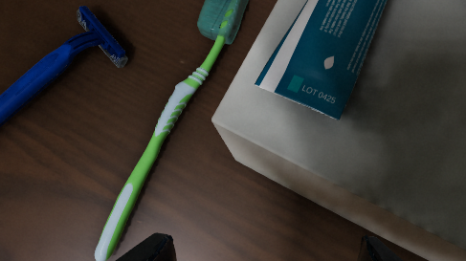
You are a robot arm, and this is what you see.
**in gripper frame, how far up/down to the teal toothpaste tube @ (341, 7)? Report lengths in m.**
0.055 meters up.

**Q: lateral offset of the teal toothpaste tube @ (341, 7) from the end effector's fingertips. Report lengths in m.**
0.025 meters to the right.

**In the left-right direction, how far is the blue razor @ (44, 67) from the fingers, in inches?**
5.3 inches to the left.

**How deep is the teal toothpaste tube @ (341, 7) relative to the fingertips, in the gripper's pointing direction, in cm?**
5.9 centimeters.

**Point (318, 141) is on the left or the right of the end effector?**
Right.

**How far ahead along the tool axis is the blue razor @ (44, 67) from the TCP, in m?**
0.138 meters.

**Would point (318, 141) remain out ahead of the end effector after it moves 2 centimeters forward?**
Yes.

